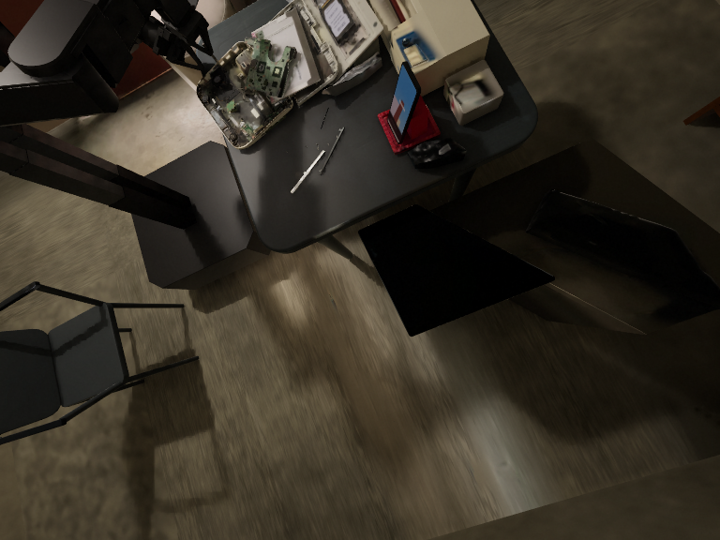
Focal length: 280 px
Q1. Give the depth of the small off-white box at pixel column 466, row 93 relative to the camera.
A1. 654 millimetres.

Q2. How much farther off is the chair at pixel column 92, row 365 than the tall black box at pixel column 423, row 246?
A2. 462 millimetres.

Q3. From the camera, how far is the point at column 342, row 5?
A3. 724 millimetres.

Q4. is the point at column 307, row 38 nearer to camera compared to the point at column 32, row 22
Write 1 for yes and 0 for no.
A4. 0

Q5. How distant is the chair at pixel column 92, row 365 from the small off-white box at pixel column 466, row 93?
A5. 1694 millimetres.

